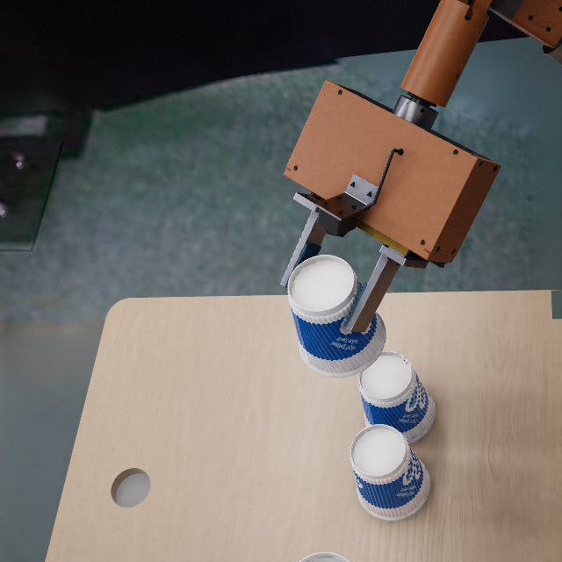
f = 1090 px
distant one of the spot at (x=252, y=409), the spot at (x=313, y=203) ... spot at (x=252, y=409)
sensor-to-spot at (x=359, y=54) distance (inches) ... 92.8
the spot at (x=446, y=82) distance to camera (inches) ... 33.5
more distant of the spot at (x=213, y=434) / the spot at (x=314, y=267) ... spot at (x=213, y=434)
estimated depth of the spot at (x=428, y=74) (inches) ... 33.4
the spot at (x=314, y=267) / the spot at (x=428, y=74) distance (inches) ... 7.3
true distance the spot at (x=252, y=409) to the spot at (x=359, y=54) (inches) ... 50.9
